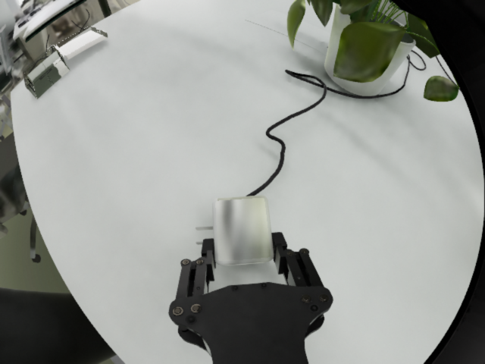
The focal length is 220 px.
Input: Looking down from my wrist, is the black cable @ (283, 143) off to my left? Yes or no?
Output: no
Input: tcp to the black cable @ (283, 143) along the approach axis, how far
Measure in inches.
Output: 3.5 inches
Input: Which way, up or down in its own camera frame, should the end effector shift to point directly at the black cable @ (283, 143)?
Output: up
